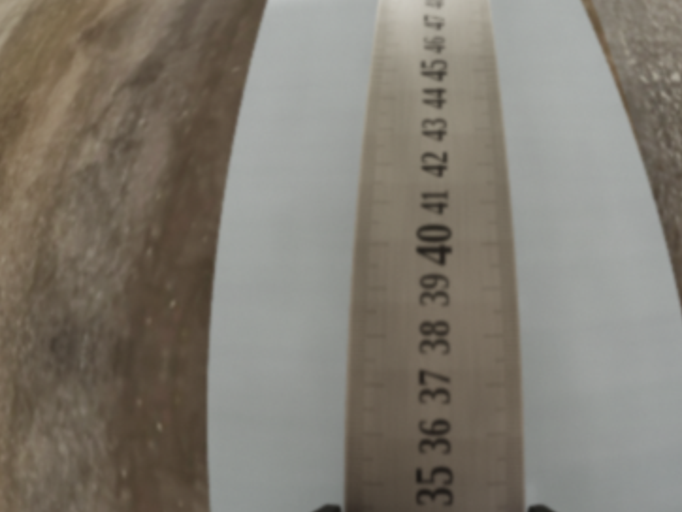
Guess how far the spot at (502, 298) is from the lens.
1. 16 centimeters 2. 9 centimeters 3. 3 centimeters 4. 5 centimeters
2. 9 centimeters
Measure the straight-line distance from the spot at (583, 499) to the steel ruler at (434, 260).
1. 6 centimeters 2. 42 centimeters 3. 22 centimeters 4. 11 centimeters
4. 11 centimeters
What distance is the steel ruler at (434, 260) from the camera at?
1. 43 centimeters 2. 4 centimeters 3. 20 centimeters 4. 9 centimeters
4. 9 centimeters
